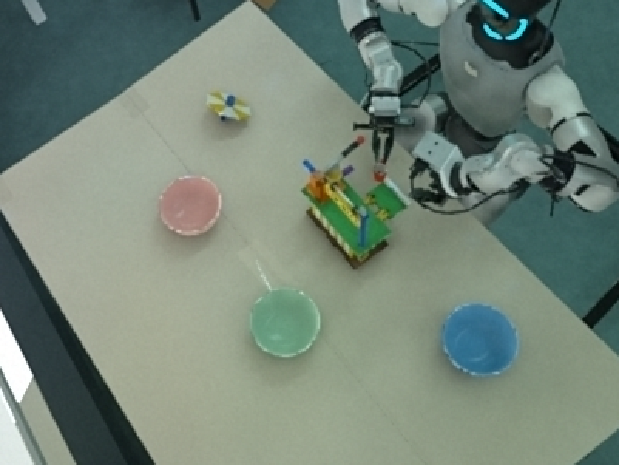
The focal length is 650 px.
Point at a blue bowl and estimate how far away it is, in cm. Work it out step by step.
Position in the image: (485, 346)
Endpoints: (441, 339), (518, 339)
Size in the image = 518 - 441 = 77 px
Physical size ≈ 13.2 cm
Distance = focal length × physical size / size in the image = 650 × 13.2 / 77 = 111.4 cm
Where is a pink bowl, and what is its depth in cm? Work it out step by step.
Position in the image: (202, 203)
Endpoints: (159, 205), (220, 205)
Size in the image = 220 - 159 = 61 px
Physical size ≈ 12.9 cm
Distance = focal length × physical size / size in the image = 650 × 12.9 / 61 = 137.5 cm
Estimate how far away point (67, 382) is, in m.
1.893
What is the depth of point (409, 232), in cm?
133.3
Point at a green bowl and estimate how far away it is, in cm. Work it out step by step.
Position in the image: (280, 319)
Endpoints: (250, 322), (319, 322)
Size in the image = 319 - 250 = 69 px
Physical size ≈ 13.2 cm
Distance = focal length × physical size / size in the image = 650 × 13.2 / 69 = 124.3 cm
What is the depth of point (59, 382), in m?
1.896
